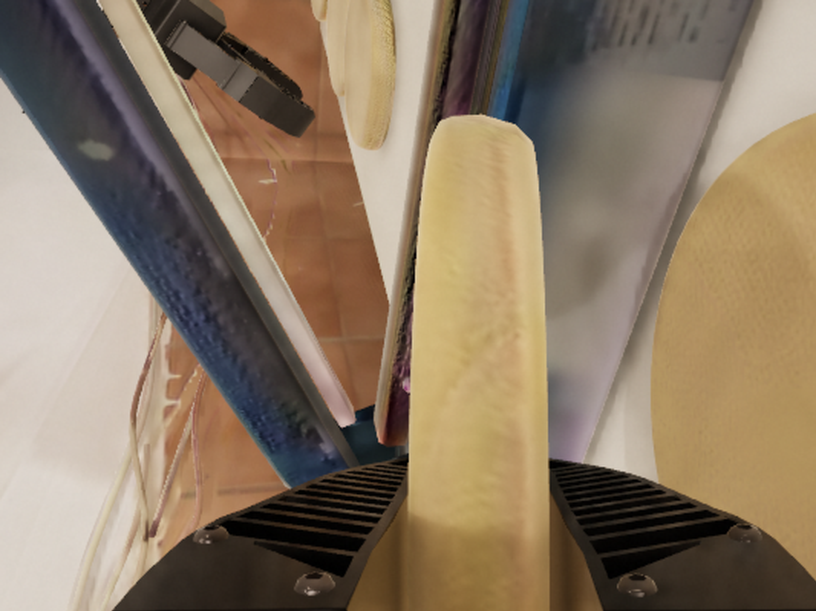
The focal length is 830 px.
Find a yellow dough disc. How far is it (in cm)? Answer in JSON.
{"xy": [456, 330], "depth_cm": 10.9}
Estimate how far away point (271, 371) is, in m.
0.298
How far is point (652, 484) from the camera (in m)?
0.120
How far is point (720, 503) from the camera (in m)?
0.225
